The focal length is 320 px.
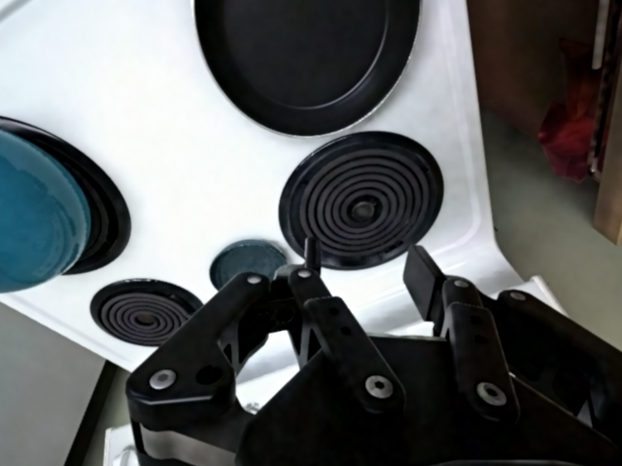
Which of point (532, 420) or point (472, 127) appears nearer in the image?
point (532, 420)

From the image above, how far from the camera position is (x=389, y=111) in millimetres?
394

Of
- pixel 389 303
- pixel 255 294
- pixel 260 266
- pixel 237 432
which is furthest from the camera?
pixel 389 303

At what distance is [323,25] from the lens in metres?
0.320

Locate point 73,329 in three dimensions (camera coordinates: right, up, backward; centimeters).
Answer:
(-42.4, -17.1, -57.6)

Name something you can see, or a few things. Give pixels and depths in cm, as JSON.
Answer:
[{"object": "small stove burner coil", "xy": [143, 314], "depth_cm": 56.1}]

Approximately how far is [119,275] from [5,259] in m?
0.192

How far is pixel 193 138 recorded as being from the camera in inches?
15.28

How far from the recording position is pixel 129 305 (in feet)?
1.779

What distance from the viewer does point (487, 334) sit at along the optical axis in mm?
89

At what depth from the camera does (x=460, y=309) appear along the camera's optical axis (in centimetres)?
9.9

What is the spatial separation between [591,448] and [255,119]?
1.102 ft

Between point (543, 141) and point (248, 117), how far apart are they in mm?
627

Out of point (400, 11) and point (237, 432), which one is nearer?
point (237, 432)

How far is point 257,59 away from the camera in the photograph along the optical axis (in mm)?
331

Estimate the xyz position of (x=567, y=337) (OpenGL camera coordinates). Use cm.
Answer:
(7.8, -3.2, -9.8)

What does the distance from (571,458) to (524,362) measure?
60 millimetres

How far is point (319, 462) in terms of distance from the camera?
0.060 metres
